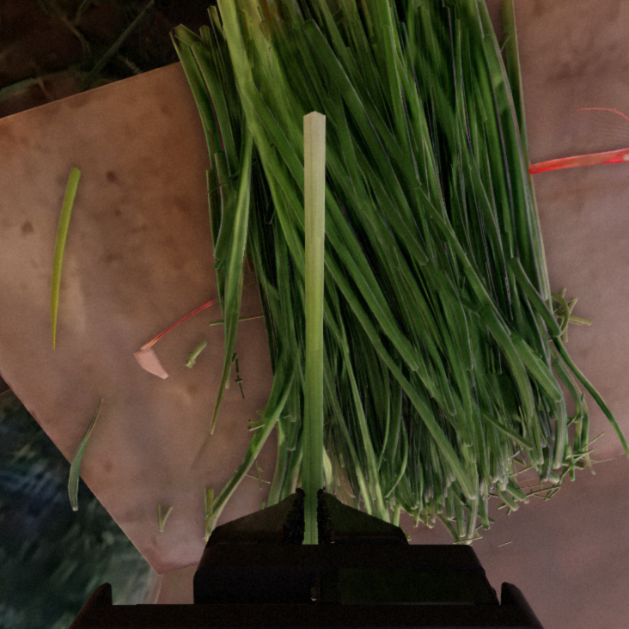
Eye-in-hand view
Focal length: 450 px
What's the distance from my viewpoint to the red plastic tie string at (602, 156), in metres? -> 0.270 metres
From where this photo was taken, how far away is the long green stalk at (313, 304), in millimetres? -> 137 millimetres
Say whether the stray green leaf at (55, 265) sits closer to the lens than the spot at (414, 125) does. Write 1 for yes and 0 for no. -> 0
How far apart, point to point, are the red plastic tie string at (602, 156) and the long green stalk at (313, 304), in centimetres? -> 23.9 centimetres
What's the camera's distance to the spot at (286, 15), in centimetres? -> 19.2 centimetres
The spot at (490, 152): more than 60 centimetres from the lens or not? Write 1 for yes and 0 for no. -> 0
